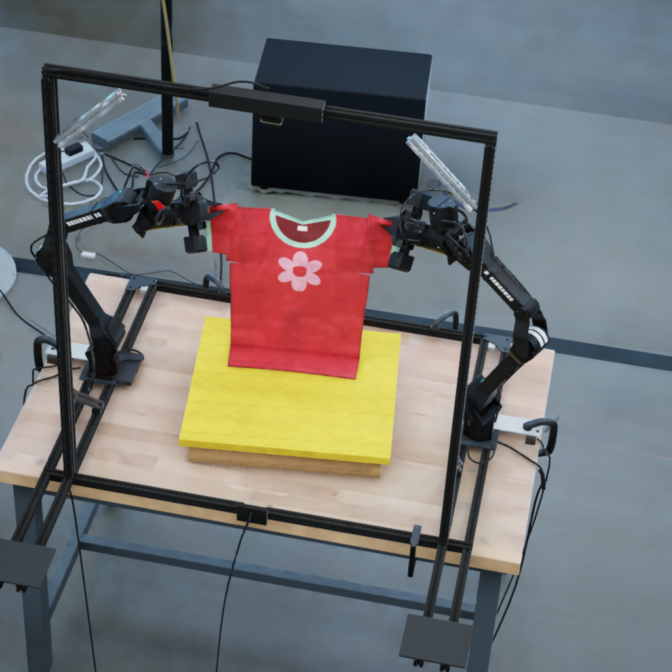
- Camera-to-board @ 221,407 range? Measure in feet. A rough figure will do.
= 14
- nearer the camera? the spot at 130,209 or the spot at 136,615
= spot at 130,209
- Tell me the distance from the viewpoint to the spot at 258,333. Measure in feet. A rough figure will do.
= 15
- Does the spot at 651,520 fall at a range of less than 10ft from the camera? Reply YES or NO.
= NO
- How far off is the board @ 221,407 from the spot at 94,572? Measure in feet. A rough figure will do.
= 3
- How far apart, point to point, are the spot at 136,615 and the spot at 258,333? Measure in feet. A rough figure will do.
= 3
